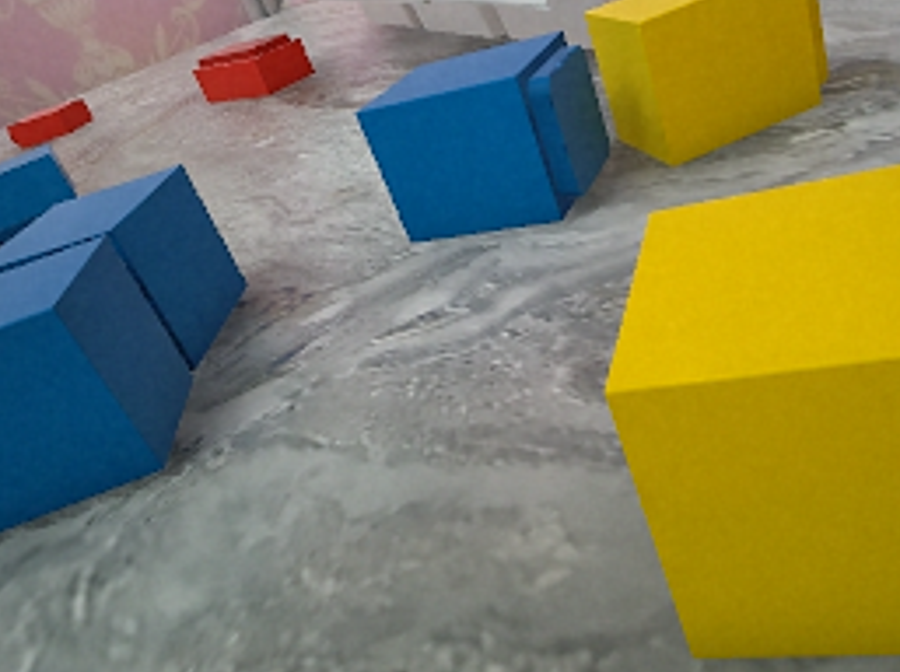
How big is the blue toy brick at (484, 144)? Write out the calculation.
True span ~ 5.1 cm
Edge pixels: (378, 171), (602, 115)
Span in pixels = sqrt((602 - 378)**2 + (171 - 115)**2) = 231 px
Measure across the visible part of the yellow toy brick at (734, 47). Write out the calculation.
True span ~ 5.0 cm
Edge pixels: (608, 97), (818, 15)
Span in pixels = sqrt((818 - 608)**2 + (97 - 15)**2) = 225 px
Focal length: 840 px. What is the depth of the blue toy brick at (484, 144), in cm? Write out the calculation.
Depth = focal length * true span / span in pixels = 840 * 5.1 / 231 = 18.5 cm
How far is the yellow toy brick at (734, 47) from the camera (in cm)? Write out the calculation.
Depth = focal length * true span / span in pixels = 840 * 5.0 / 225 = 18.7 cm
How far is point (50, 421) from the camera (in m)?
0.13
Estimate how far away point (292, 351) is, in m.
0.17
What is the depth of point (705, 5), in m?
0.17
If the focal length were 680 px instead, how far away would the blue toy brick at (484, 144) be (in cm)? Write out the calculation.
Depth = focal length * true span / span in pixels = 680 * 5.1 / 231 = 15.0 cm
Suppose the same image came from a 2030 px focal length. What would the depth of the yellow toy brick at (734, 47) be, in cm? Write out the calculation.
Depth = focal length * true span / span in pixels = 2030 * 5.0 / 225 = 45.1 cm
